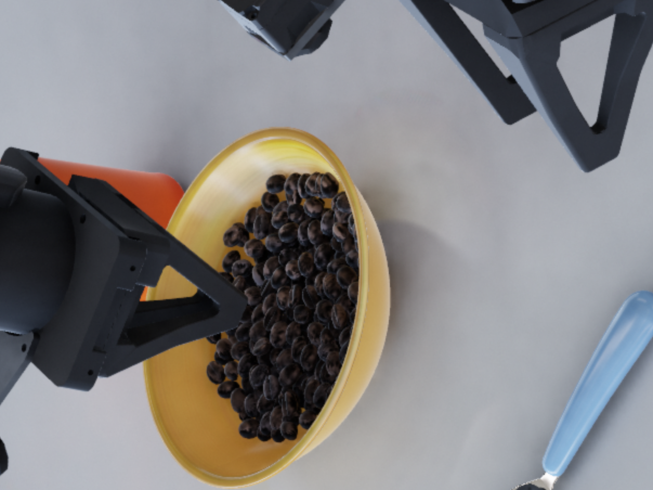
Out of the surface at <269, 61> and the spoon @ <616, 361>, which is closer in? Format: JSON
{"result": "spoon @ <616, 361>"}
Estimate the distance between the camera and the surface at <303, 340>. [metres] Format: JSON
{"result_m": 1.36}
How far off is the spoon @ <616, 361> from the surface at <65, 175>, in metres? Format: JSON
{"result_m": 0.33}
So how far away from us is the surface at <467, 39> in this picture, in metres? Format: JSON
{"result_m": 1.11}
